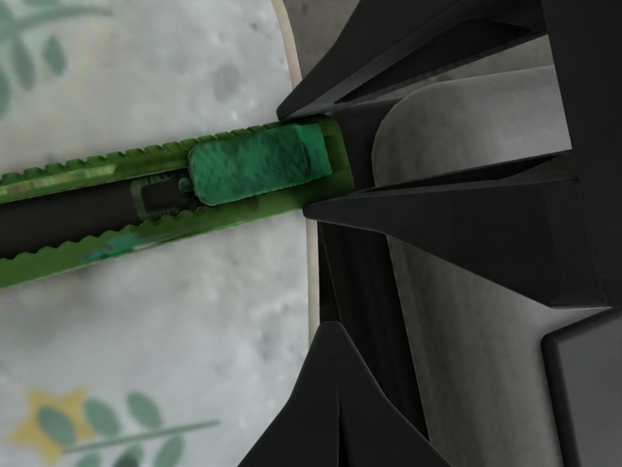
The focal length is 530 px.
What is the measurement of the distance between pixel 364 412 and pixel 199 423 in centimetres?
9.0

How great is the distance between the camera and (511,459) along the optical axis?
26.9 cm

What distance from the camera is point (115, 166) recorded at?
0.397 ft

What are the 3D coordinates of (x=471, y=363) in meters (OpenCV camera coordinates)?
(0.081, 0.066, 0.270)

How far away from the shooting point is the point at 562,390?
262 millimetres

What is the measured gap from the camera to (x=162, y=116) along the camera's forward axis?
0.151 meters

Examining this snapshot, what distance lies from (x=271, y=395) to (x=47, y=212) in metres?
0.084

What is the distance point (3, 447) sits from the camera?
0.443 feet

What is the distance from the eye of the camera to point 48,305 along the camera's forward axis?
5.49 inches

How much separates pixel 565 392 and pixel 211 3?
9.33 inches

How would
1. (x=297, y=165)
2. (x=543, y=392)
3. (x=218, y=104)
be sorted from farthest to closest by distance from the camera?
1. (x=543, y=392)
2. (x=218, y=104)
3. (x=297, y=165)

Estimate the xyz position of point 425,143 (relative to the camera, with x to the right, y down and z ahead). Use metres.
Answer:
(0.057, -0.044, 0.263)

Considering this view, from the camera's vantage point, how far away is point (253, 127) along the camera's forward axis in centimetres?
13.5

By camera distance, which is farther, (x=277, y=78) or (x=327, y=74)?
(x=277, y=78)

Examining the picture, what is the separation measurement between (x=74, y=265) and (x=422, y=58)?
0.093 meters

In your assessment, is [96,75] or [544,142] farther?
[544,142]

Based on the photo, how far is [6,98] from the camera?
0.137 metres
